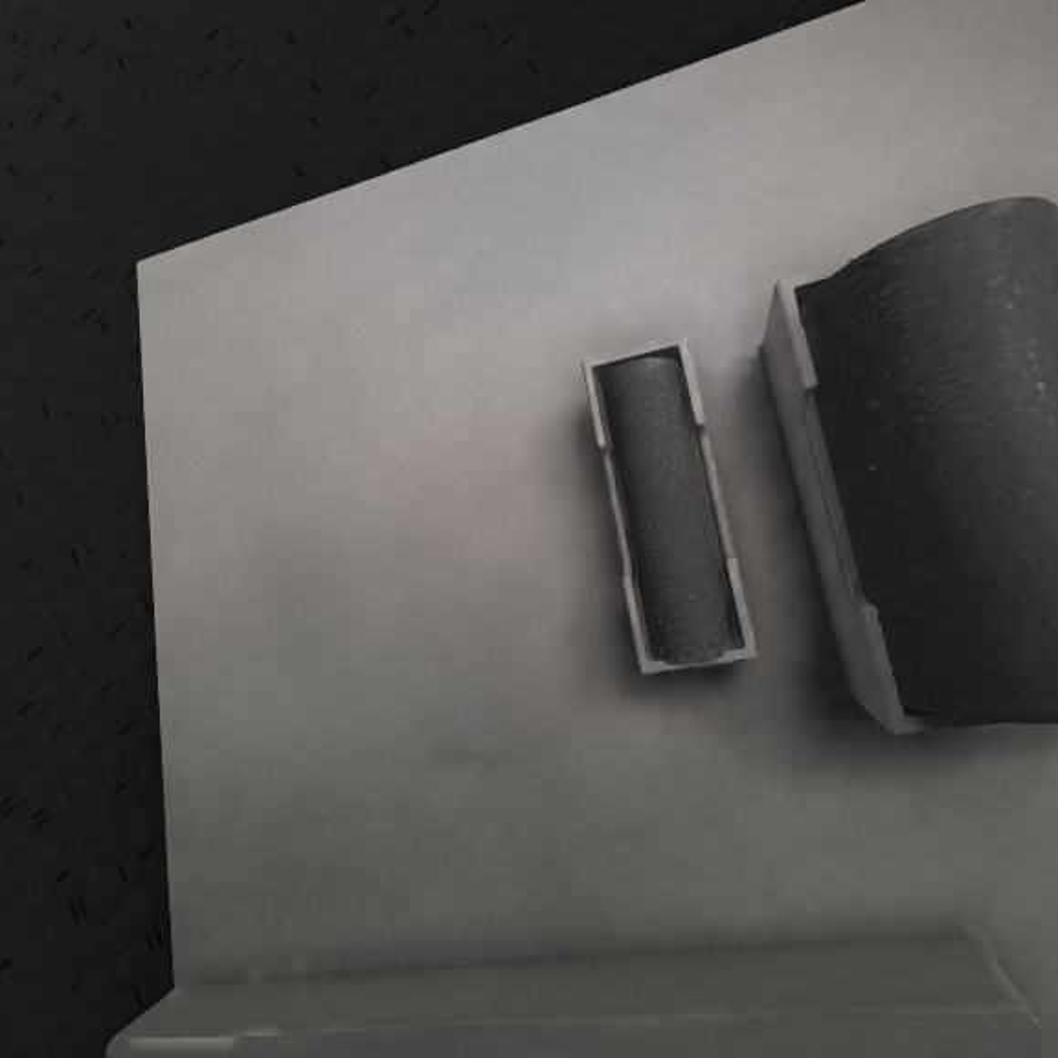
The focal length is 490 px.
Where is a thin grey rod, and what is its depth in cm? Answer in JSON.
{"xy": [665, 537], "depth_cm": 7.7}
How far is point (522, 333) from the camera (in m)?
0.101
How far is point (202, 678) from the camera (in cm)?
10.8
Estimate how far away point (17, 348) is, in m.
0.140
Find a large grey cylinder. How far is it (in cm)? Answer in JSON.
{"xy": [1025, 621], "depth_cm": 5.2}
